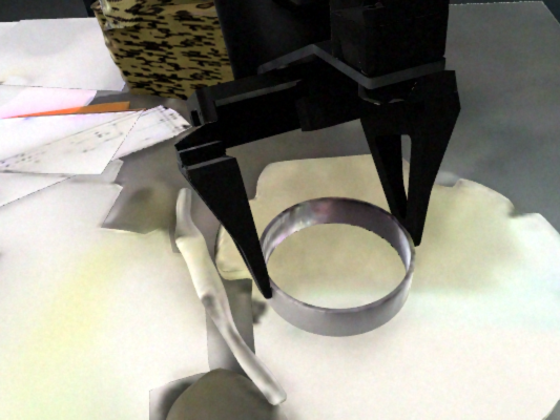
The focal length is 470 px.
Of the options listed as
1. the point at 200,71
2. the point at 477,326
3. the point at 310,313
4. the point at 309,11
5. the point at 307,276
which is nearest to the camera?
the point at 309,11

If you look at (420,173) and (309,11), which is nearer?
(309,11)

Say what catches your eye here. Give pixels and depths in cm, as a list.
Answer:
- white paper sheet [71, 54]: 59.2 cm
- metallic grey ring [291, 313]: 22.6 cm
- orange card [105, 107]: 47.6 cm
- wavy off-white strip [227, 328]: 25.3 cm

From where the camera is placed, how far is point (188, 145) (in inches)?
8.93

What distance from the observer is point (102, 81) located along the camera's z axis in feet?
1.72

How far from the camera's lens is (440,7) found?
0.12 metres

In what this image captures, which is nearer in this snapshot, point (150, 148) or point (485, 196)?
point (485, 196)

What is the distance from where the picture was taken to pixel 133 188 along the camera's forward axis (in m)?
0.38

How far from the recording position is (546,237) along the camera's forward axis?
282mm

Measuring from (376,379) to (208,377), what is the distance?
0.08 meters

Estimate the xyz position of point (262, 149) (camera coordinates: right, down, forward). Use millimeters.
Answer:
(-15, -52, 400)

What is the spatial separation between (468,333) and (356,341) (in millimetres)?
57

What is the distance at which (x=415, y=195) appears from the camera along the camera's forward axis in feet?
0.76

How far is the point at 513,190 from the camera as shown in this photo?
333 millimetres

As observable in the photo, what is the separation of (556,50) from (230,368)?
1.525 feet

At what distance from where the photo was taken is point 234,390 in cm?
22.5

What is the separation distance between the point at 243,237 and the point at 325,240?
106 mm

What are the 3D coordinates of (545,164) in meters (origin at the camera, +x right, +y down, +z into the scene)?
(0.200, -0.034, 0.351)
